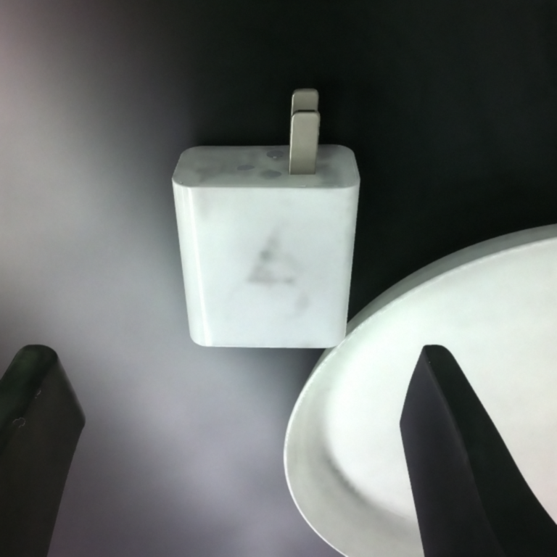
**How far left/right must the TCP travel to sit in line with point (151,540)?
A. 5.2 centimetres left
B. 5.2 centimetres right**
A. 5.2 centimetres left

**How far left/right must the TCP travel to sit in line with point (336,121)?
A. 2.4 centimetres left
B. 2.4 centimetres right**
B. 2.4 centimetres right

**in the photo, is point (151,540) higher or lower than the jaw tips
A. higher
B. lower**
B. lower

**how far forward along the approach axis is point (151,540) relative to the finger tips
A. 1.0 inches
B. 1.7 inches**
B. 1.7 inches

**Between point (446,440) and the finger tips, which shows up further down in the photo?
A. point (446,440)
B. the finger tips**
A. point (446,440)

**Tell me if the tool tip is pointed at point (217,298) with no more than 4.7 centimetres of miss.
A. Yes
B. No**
A. Yes

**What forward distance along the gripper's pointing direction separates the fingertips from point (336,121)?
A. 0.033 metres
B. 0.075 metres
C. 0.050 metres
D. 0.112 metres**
B. 0.075 metres

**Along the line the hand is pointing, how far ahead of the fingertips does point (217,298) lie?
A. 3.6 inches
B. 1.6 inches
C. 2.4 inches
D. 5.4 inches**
B. 1.6 inches

